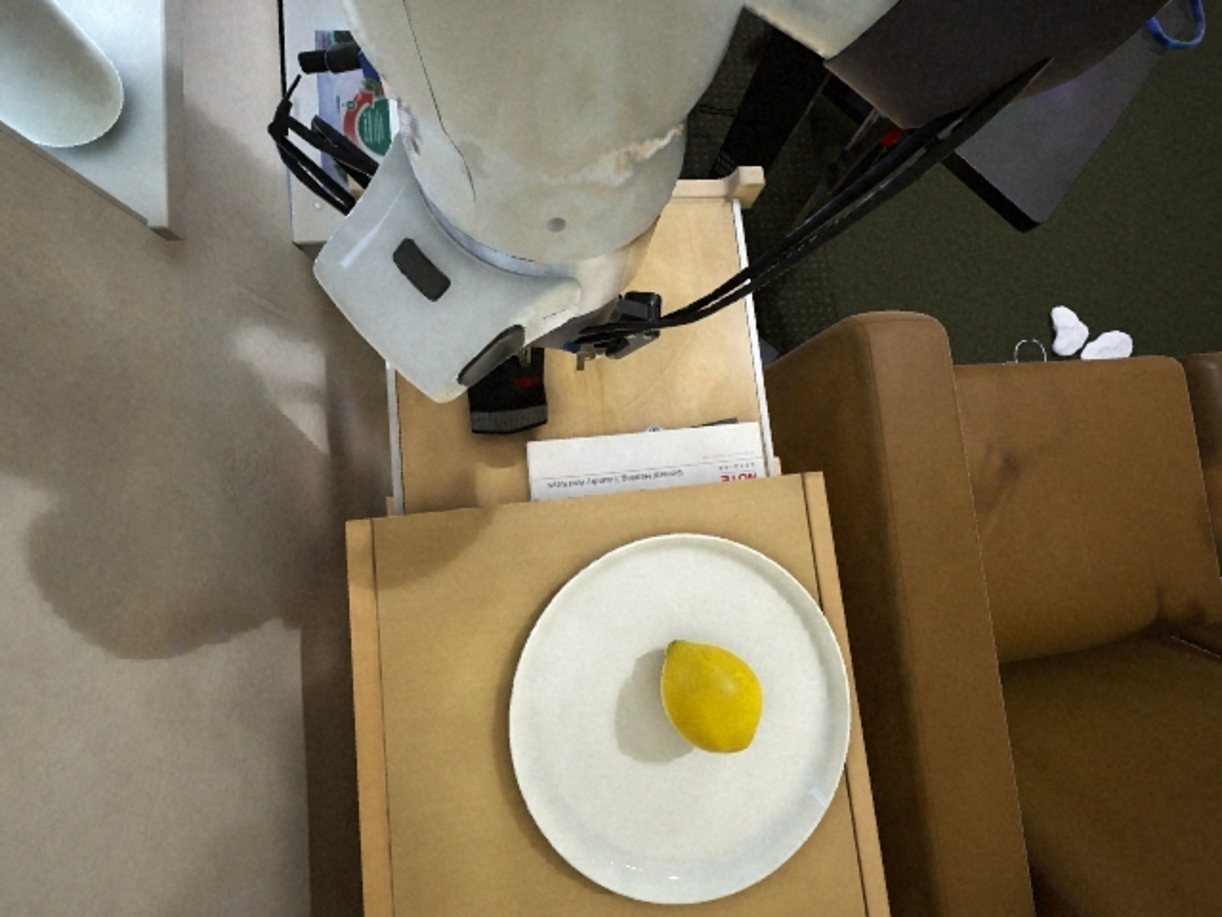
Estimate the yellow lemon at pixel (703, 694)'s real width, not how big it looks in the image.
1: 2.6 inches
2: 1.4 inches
1
